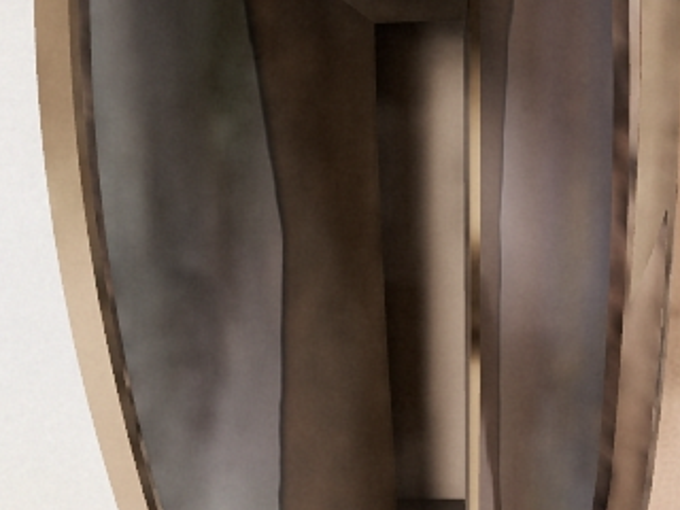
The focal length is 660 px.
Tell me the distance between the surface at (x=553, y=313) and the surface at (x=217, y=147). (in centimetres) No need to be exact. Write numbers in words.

Seven centimetres.

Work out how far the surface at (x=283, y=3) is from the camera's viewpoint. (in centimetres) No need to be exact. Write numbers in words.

Fifteen centimetres.

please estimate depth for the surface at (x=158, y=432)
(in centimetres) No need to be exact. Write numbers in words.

Nine centimetres.

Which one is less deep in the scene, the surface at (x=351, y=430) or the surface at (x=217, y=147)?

The surface at (x=217, y=147).

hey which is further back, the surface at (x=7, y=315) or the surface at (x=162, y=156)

The surface at (x=7, y=315).

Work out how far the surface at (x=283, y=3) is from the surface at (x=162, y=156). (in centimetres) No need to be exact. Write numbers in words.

Seven centimetres.

